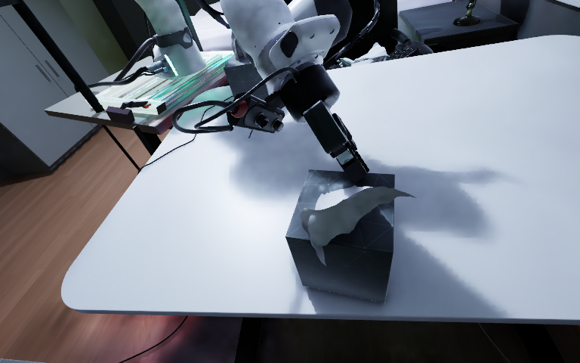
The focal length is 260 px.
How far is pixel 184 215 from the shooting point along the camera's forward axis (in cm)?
51.0

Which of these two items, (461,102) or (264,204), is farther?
(461,102)

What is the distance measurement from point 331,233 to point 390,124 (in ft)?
1.492

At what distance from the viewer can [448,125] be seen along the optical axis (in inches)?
21.83

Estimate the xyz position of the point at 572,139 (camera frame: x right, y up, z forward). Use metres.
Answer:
(0.508, 0.075, 0.461)

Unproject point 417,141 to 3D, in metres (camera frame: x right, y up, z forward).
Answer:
(0.267, 0.085, 0.537)

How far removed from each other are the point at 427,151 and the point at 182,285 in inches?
19.90

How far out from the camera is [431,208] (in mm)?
414

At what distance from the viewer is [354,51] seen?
1221 mm

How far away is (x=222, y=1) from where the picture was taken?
0.371 m

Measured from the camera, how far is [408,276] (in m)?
0.345

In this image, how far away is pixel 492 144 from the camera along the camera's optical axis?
1.605ft

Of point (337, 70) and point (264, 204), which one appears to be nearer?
point (264, 204)

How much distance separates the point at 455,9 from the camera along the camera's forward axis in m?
1.315

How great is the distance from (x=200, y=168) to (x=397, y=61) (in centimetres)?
70.0

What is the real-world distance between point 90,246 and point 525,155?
825 millimetres

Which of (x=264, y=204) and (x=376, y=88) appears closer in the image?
(x=264, y=204)

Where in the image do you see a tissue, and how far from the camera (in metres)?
(328, 218), 0.212 metres

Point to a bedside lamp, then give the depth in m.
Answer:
(474,21), 1.110 m
